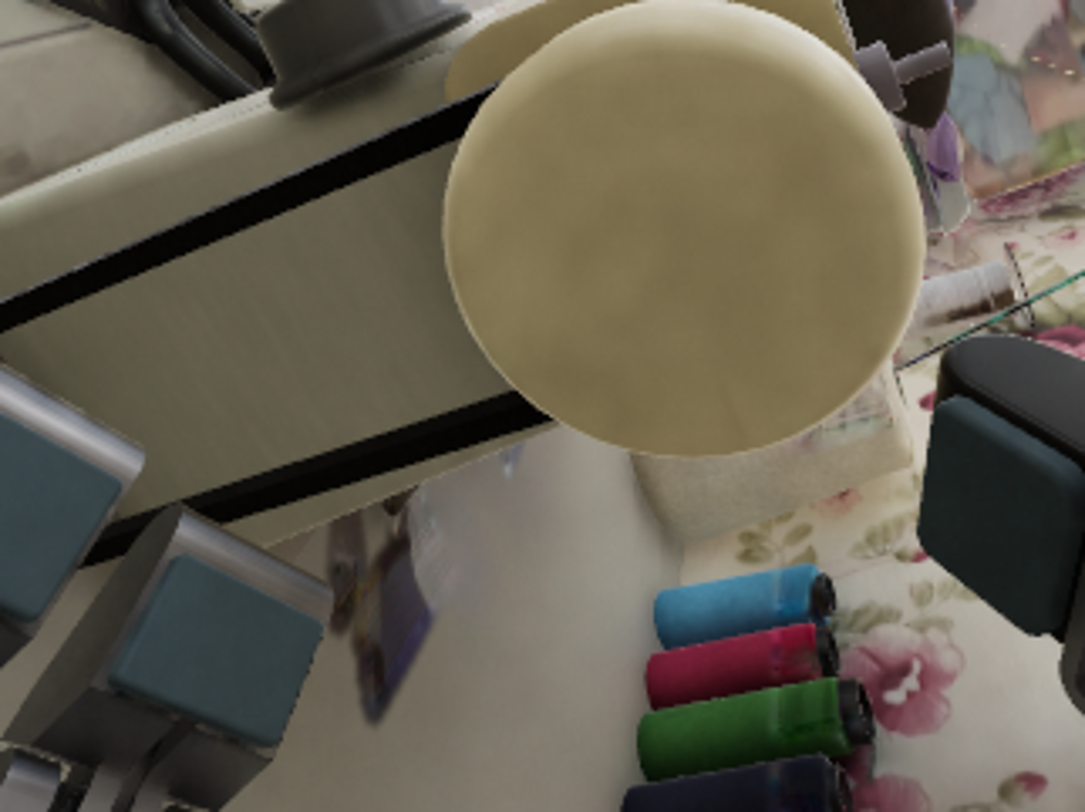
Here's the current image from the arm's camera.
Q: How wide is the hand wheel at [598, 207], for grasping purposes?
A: About 74 mm.
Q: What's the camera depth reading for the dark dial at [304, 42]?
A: About 192 mm.
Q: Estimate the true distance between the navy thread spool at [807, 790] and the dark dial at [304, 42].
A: About 388 mm.
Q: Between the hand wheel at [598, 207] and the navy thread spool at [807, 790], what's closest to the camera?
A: The hand wheel.
